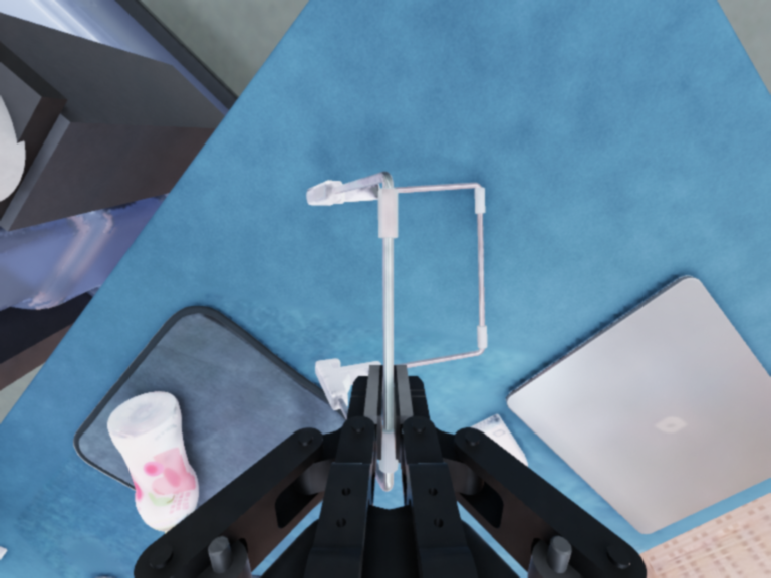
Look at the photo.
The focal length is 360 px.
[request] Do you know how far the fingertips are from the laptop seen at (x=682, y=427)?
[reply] Distance from the claw tips to the laptop seen at (x=682, y=427) is estimated at 410 mm.
